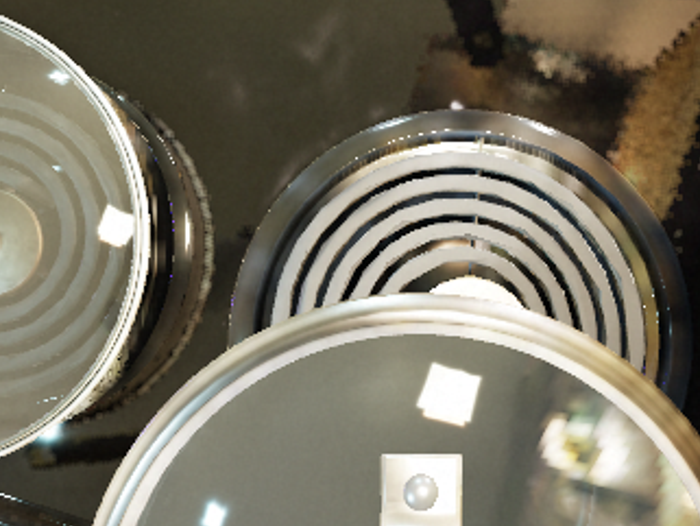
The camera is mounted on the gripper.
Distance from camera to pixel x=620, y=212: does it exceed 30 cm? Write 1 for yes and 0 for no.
0
